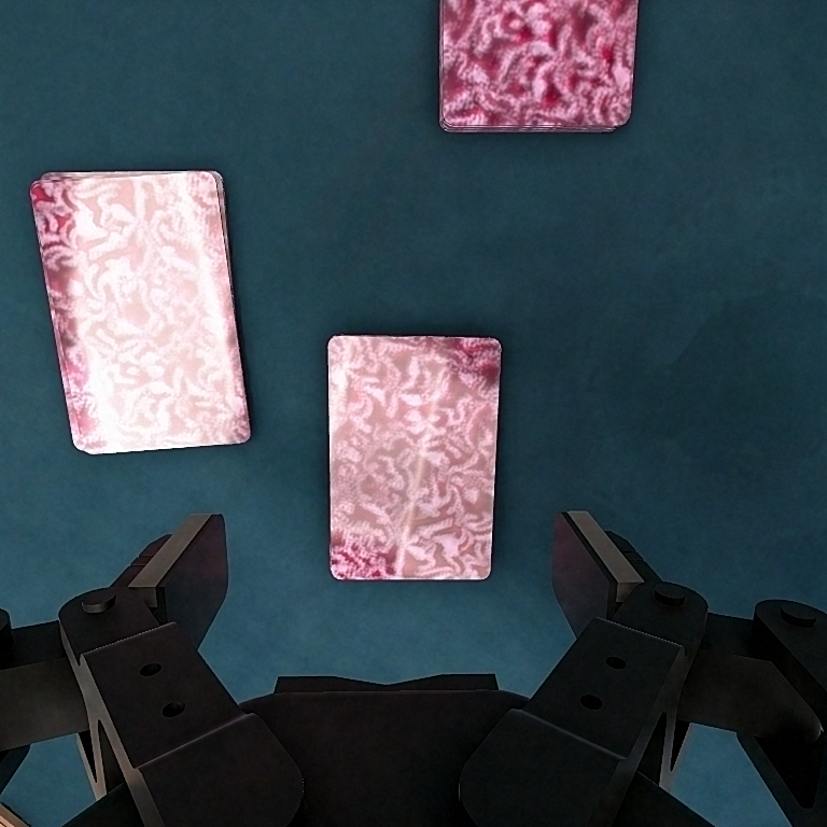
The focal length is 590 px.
Please report the up or down distance, in the wrist camera image, between the gripper's pointing line and the spot at 495,10.
A. up 14 cm
B. down 14 cm
A. up 14 cm
Please report the up or down distance, in the wrist camera image, between the gripper's pointing line and the spot at 176,349.
A. up 4 cm
B. down 4 cm
A. up 4 cm
Please report the up or down distance, in the wrist camera image, between the gripper's pointing line and the spot at 708,279.
A. down 6 cm
B. up 6 cm
B. up 6 cm
